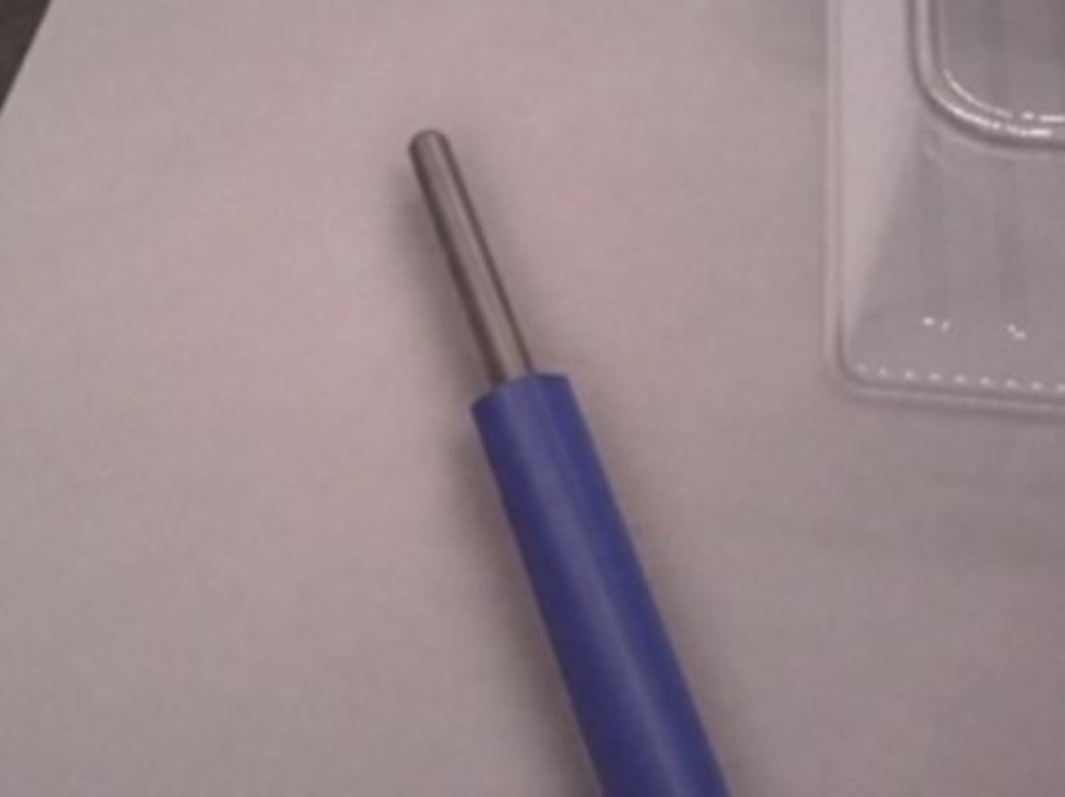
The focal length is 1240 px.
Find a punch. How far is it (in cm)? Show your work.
Pixel: (579, 583)
Endpoints: (498, 493), (598, 454)
Apparent size = √((598 - 498)² + (493 - 454)²) = 107 px
Real size ≈ 1.4 cm
Depth = focal length · real size / apparent size = 1240 · 1.4 / 107 = 16.2 cm
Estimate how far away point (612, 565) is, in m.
0.153
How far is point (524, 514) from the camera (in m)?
0.159
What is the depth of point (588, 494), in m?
0.158
